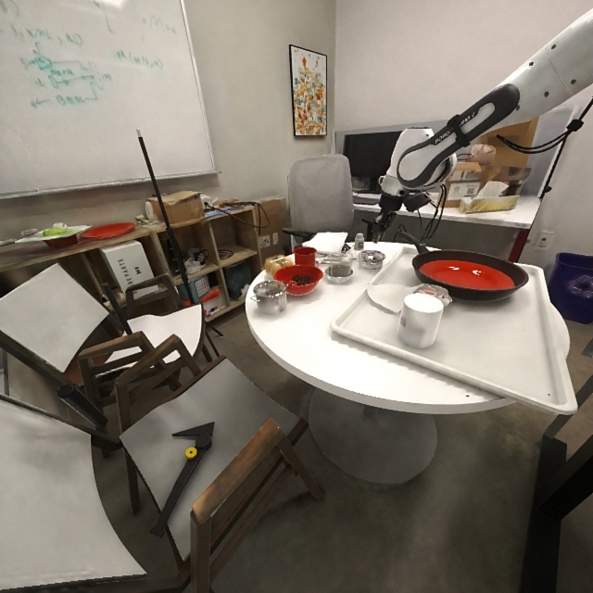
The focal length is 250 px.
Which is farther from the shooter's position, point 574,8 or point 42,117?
point 574,8

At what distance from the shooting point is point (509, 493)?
2.988 ft

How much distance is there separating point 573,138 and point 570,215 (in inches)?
19.08

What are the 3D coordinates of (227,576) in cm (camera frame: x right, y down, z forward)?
(-21.4, 86.8, 77.1)

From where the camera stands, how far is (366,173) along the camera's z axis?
234.2 cm

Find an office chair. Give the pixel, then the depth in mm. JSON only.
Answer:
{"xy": [312, 195], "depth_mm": 1831}

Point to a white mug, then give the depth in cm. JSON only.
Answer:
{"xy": [422, 329], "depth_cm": 54.3}

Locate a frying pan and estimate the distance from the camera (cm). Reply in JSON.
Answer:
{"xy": [517, 271], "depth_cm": 76.5}

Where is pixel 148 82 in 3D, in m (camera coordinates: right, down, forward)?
(-0.827, -1.195, 1.393)

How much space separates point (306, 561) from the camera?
789 millimetres

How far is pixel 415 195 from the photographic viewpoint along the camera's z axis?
0.78 m

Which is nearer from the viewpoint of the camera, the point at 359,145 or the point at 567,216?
the point at 567,216

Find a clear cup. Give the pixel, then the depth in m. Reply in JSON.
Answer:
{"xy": [341, 264], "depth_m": 0.837}

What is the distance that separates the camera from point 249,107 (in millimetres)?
1872

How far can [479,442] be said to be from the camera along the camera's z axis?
3.507 ft

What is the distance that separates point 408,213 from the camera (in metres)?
1.67

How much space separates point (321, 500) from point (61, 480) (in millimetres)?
799

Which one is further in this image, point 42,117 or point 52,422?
point 42,117

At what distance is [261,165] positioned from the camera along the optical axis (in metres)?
2.10

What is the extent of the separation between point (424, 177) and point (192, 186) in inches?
63.30

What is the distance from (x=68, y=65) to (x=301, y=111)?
64.29 inches
